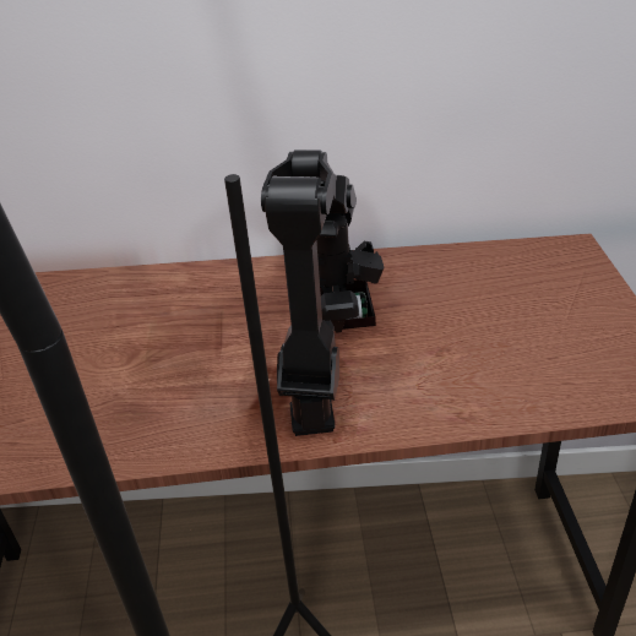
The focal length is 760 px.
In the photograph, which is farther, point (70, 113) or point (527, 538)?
point (527, 538)

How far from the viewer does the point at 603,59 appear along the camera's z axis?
131.1 centimetres

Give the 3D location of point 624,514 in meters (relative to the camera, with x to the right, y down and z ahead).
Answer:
(0.751, 0.481, 1.882)

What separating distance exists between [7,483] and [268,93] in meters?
0.770

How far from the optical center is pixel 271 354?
1.302 meters

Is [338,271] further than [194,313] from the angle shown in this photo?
No

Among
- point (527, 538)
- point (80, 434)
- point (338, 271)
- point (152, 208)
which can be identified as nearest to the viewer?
point (80, 434)

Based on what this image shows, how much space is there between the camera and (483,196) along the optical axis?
1.472m

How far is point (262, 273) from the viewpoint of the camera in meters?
1.492

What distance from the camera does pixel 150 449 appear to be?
1.150 meters

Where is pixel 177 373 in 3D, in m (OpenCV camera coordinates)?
(-0.239, 0.093, 1.280)

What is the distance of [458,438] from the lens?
113.0cm

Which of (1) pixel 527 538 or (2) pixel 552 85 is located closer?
(2) pixel 552 85

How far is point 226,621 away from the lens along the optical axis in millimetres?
1721

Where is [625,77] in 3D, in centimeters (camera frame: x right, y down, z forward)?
(53.6, -41.9, 133.2)

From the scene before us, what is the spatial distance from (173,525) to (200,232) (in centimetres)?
83.3

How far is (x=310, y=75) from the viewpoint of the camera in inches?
51.64

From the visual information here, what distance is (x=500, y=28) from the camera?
1272mm

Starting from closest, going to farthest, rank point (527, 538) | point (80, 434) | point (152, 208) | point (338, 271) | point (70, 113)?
point (80, 434)
point (338, 271)
point (70, 113)
point (152, 208)
point (527, 538)

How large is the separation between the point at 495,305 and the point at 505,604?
756 mm

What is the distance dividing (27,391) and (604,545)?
4.444ft

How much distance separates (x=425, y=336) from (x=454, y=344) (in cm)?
5.2

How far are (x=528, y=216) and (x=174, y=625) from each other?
118.4cm
